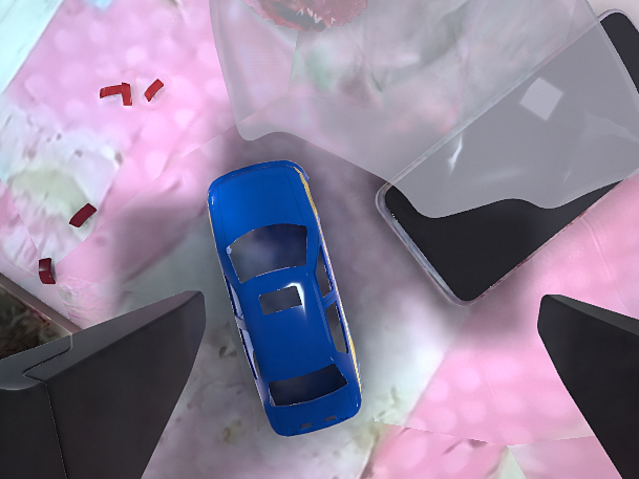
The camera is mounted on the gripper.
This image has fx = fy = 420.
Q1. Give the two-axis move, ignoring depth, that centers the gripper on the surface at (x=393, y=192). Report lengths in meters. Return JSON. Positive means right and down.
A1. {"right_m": 0.019, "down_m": -0.010}

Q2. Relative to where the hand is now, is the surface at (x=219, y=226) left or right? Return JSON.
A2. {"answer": "left"}

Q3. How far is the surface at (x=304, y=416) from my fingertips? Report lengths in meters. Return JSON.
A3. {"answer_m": 0.109}

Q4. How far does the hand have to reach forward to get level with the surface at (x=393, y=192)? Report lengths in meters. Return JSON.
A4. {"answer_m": 0.107}

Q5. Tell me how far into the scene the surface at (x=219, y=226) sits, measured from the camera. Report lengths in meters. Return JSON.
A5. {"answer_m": 0.194}

